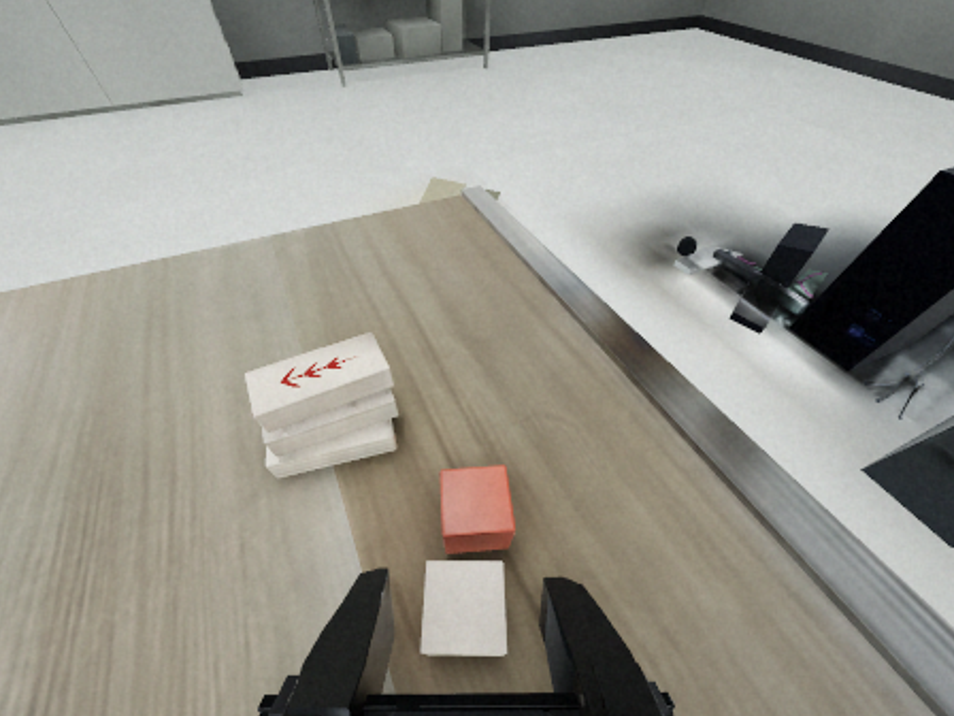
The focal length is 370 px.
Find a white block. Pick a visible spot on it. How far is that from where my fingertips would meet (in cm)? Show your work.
Where the fingertips would meet: at (467, 595), depth ≈ 13.0 cm
White block: at (311, 391), depth ≈ 16.4 cm
Ahead = object depth - fingertip depth = 16.4 - 13.0 = 3.4 cm
Right of the fingertips ≈ -6.9 cm
Down from the fingertips ≈ -7.3 cm
Straight-line distance = √(ahead² + right² + down²) = √(3.4² + (-6.9)² + (-7.3)²) = 10.6 cm
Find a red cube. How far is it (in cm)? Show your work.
Location: (478, 514)
Opposite edges: (473, 466), (480, 551)
Apparent span = √((480 - 473)² + (551 - 466)²) = 85 px
Actual span ≈ 3.7 cm
Depth = focal length · actual span / apparent span = 370 · 3.7 / 85 = 16.1 cm
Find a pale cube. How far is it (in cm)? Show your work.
Location: (454, 612)
Opposite edges: (424, 608), (504, 608)
Apparent span = 504 - 424 = 80 px
Actual span ≈ 2.8 cm
Depth = focal length · actual span / apparent span = 370 · 2.8 / 80 = 12.9 cm
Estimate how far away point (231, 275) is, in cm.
28.1
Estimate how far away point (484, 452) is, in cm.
19.5
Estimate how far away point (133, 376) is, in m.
0.223
